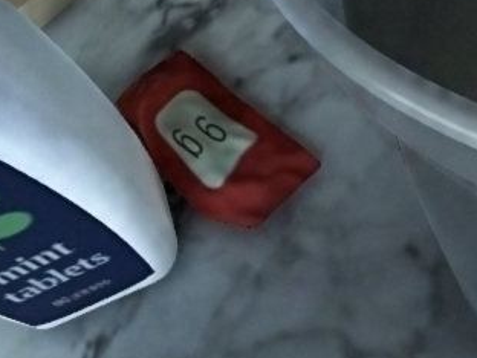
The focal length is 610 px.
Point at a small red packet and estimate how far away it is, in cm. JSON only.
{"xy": [214, 130], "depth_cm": 19.5}
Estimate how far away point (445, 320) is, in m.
0.149
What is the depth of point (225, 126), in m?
0.195
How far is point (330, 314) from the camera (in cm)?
16.1
